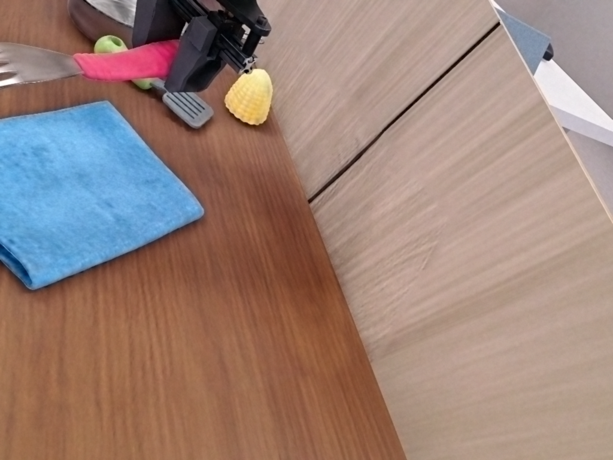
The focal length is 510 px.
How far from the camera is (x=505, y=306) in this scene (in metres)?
0.23

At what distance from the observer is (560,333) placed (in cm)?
20.9

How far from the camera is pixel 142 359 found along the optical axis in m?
0.24

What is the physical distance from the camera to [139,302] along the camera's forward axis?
10.04 inches

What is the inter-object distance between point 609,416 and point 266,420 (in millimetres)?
145

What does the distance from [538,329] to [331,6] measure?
0.28 metres

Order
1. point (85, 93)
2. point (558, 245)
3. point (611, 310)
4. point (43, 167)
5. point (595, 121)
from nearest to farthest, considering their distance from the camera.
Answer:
point (611, 310)
point (558, 245)
point (43, 167)
point (85, 93)
point (595, 121)

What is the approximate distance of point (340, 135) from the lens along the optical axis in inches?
14.09

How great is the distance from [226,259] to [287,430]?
10.4cm

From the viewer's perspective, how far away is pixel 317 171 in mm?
377

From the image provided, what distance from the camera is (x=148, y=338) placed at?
24.4 cm

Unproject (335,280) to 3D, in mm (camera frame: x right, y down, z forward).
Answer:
(19, 33, 338)

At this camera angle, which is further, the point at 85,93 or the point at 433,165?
the point at 85,93

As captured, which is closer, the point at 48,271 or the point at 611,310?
the point at 611,310

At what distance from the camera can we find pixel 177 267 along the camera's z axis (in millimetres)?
281

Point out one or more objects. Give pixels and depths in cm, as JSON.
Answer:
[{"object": "red handled fork", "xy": [44, 60], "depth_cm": 24.9}, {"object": "blue cloth", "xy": [63, 158], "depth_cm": 28.5}]

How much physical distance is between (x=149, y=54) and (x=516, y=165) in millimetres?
207

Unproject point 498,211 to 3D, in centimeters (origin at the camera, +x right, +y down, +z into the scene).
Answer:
(9.0, -0.9, 24.1)
